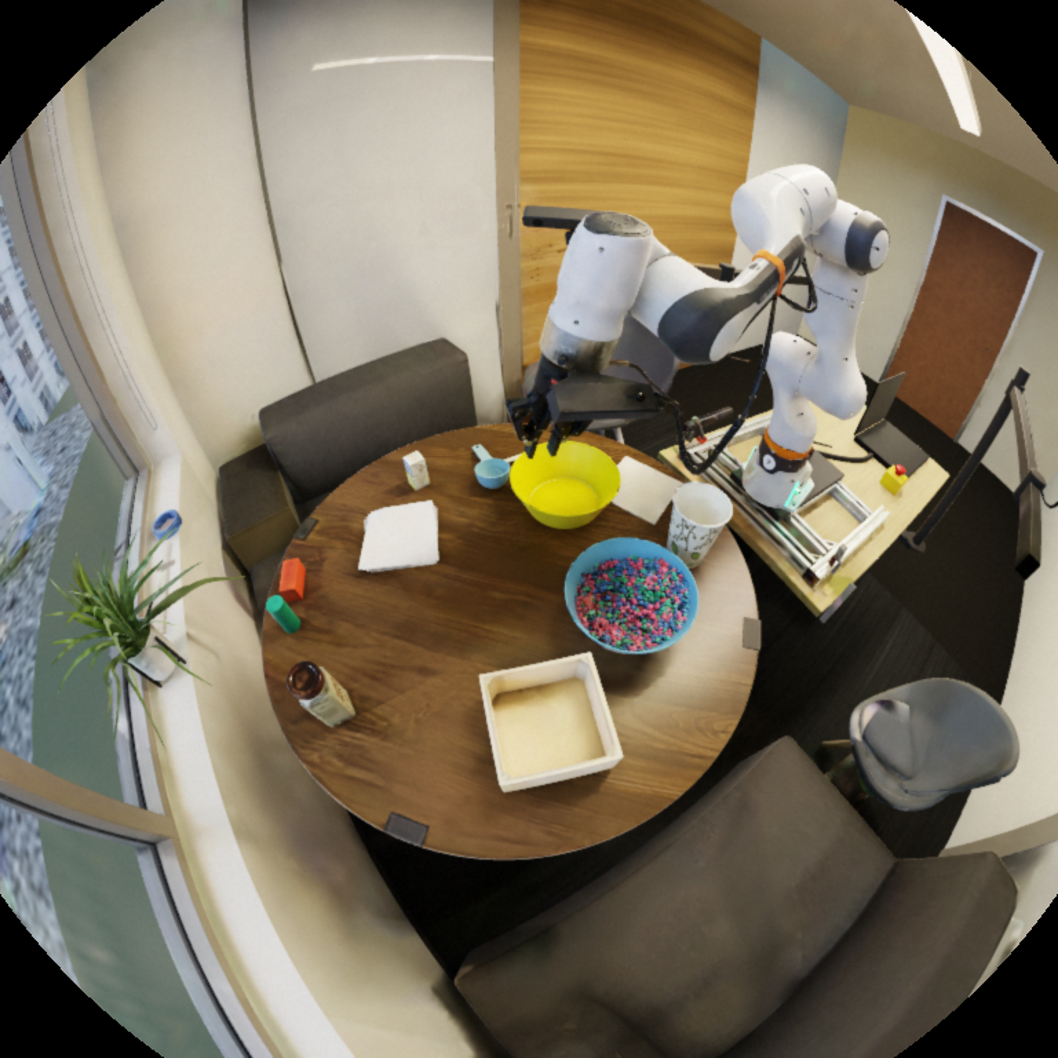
Q1. So how far away from us is the yellow bowl located at (555, 486) in this picture?
A1. ~29.9 inches

Q2. How wide should I open the fingers to get around the white napkins located at (387, 543)?
A2. ~4.8 inches

Q3. Report the point-to-point distance between the potted plant located at (138, 648) and the paper cup located at (699, 506).
A3. ~41.6 inches

